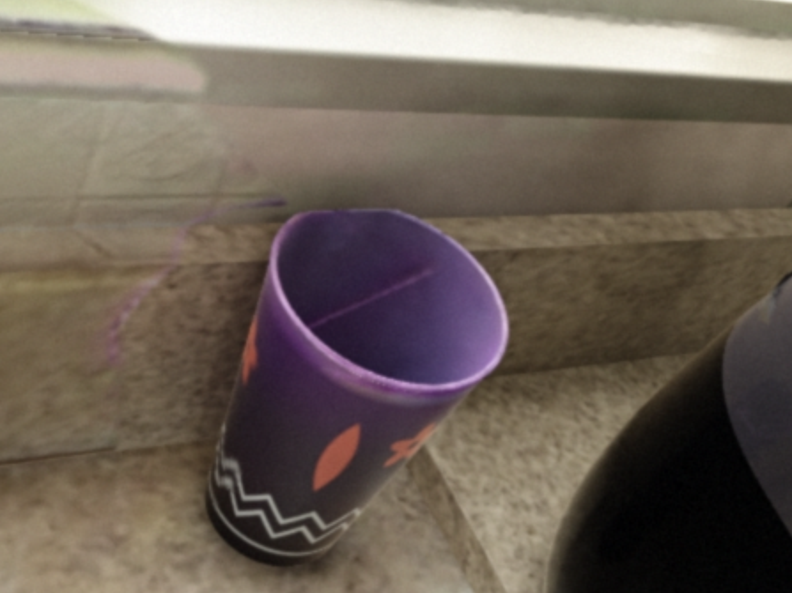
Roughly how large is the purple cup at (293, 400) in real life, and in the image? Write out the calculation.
True size ≈ 14.7 cm
Endpoints: (204, 498), (446, 234)
Size in pixels = sqrt((446 - 204)^2 + (498 - 234)^2) = 358 px
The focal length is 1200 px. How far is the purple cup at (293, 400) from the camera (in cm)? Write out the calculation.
Depth = focal length * true size / size in pixels = 1200 * 14.7 / 358 = 49.3 cm
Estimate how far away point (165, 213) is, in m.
0.43
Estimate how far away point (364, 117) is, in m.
0.44
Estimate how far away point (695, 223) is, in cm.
57.8
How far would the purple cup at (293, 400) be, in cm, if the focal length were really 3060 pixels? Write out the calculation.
Depth = focal length * true size / size in pixels = 3060 * 14.7 / 358 = 125.6 cm
